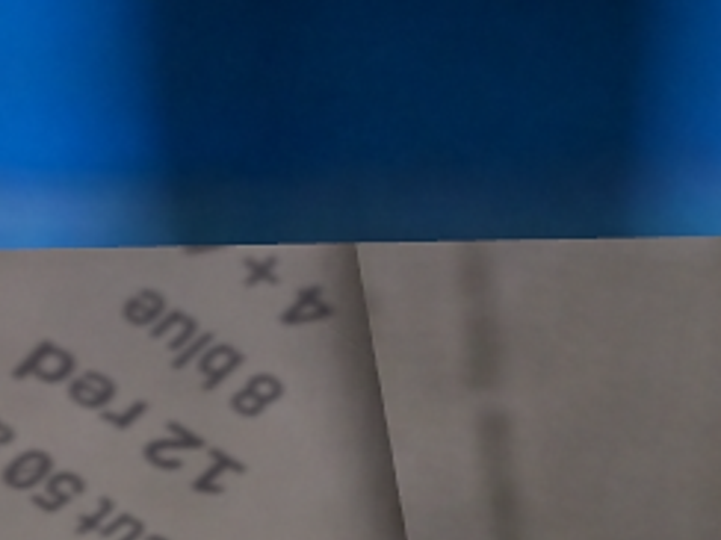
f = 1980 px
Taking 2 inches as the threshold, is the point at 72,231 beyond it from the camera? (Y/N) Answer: Y
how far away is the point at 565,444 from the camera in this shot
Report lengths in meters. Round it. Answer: 0.22
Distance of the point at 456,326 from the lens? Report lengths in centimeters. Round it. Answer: 21
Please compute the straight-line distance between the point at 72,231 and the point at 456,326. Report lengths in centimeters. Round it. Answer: 12
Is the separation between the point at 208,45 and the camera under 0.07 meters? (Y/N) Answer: N
